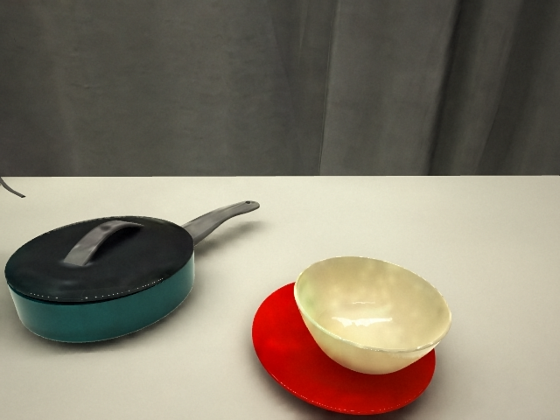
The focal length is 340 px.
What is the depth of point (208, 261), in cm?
28.6
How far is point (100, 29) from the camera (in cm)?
56.9
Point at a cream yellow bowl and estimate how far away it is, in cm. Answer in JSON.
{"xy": [371, 328], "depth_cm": 20.9}
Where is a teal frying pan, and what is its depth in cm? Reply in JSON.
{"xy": [144, 311], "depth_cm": 20.3}
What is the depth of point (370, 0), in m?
0.593
